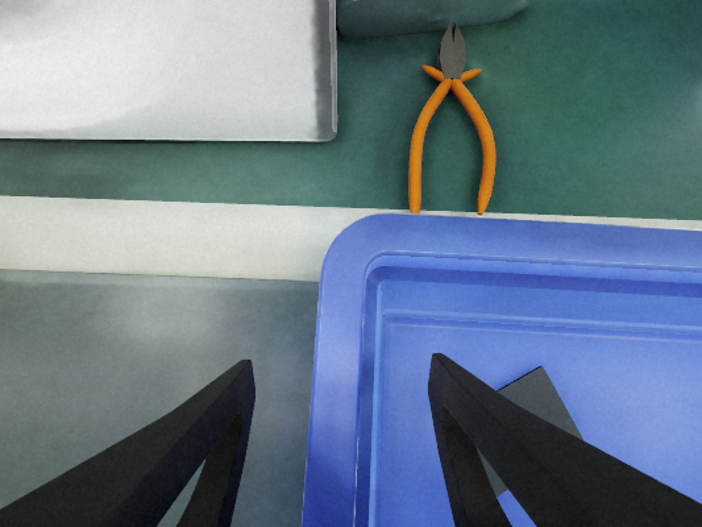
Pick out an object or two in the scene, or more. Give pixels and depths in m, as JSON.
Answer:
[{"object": "orange pliers", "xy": [451, 54], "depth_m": 0.186}]

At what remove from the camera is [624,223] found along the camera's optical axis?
173 mm

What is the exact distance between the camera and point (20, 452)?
146 millimetres

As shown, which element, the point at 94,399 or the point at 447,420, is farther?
the point at 94,399

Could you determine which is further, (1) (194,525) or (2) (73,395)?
(2) (73,395)

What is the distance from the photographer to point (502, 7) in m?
0.19

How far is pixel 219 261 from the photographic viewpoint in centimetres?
16.5

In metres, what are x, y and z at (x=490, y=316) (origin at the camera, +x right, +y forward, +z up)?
(0.059, 0.153, -0.022)

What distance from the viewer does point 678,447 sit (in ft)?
0.49

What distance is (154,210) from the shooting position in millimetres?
171

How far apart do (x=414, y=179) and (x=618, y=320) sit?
102 millimetres

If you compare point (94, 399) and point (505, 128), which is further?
point (505, 128)

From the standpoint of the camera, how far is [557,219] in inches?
6.82

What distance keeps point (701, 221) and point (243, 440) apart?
0.722ft

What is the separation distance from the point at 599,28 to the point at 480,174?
0.12m

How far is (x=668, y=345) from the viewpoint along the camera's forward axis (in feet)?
0.52

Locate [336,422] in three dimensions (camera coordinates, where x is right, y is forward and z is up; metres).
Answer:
(-0.004, 0.091, -0.040)

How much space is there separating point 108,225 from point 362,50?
0.524 ft
